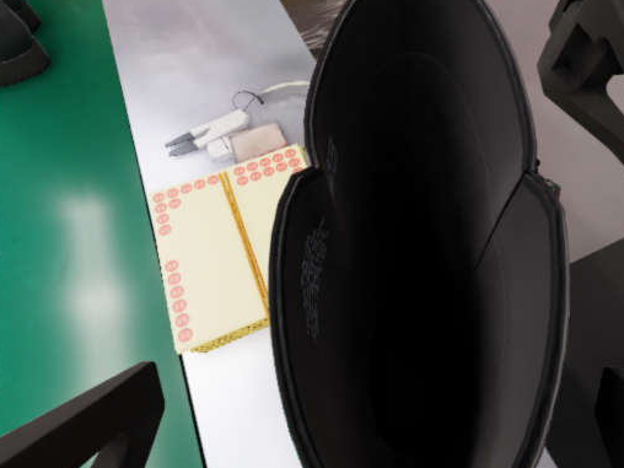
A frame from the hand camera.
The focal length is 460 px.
I can touch the point at (480, 103) with my fingertips by moving 3.2 cm to the right, 5.2 cm up and 6.6 cm forward.
Looking down the gripper's axis, the fingertips are behind the black boot at (467, 306) by 6.6 cm.
Laterally, the black boot at (467, 306) lies away from the gripper tips by 3.4 cm to the right.
